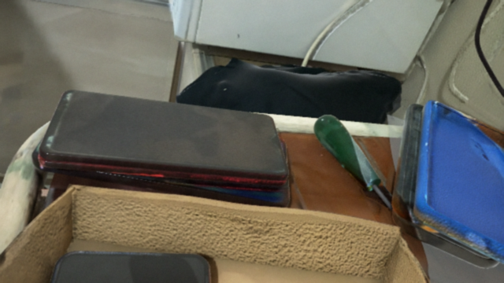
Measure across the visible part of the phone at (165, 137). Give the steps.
Real span ~ 15.3 cm
Edges: (47, 127), (281, 147)
Apparent span = sqrt((281 - 47)**2 + (147 - 127)**2) = 235 px
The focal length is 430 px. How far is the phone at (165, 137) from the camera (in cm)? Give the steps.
Depth = focal length * real span / apparent span = 430 * 15.3 / 235 = 28.0 cm
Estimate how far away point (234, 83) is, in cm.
56.2
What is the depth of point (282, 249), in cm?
24.2
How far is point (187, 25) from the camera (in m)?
0.694
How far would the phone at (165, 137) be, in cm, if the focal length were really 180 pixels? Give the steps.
Depth = focal length * real span / apparent span = 180 * 15.3 / 235 = 11.7 cm
